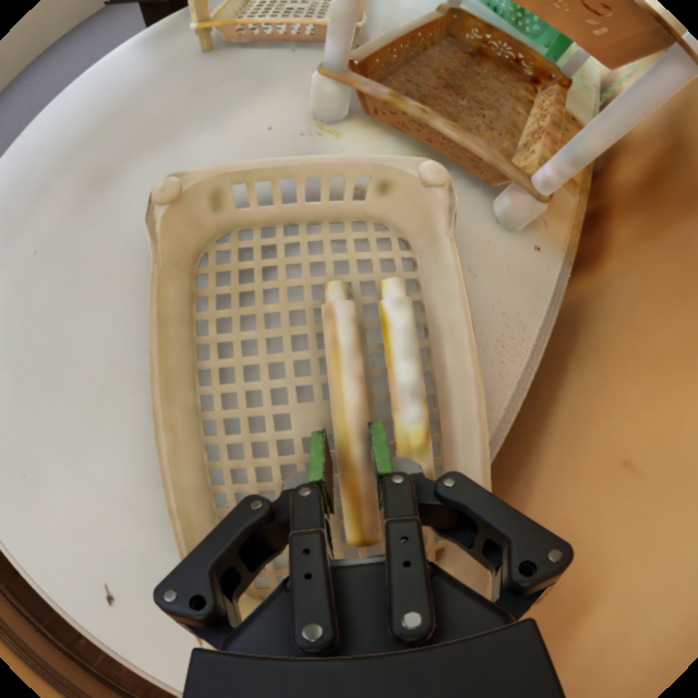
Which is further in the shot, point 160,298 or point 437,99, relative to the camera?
point 437,99

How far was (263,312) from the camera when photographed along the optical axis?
0.584ft

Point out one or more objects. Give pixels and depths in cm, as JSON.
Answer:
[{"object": "cream leg", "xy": [352, 394], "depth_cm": 15.9}, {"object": "cream shelf rack", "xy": [227, 23], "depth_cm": 17.5}]

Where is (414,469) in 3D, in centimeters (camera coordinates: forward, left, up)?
(12.2, -2.7, -4.9)

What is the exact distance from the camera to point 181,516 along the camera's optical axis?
135 millimetres

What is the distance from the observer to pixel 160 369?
145 mm

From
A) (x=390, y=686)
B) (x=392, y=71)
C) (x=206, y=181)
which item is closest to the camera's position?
(x=390, y=686)

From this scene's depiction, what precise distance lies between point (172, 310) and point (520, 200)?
0.230 meters

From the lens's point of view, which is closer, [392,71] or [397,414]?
[397,414]

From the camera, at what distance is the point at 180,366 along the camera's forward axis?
0.519 ft

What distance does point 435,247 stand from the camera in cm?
18.1

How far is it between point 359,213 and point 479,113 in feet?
0.605

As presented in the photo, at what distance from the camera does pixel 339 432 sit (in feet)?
0.518

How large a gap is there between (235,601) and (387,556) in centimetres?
6.1

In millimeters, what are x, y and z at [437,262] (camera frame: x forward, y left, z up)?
(181, -53, 51)

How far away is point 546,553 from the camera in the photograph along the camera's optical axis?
2.73 inches

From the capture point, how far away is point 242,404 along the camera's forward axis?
0.169m

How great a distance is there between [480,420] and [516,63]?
43.6 centimetres
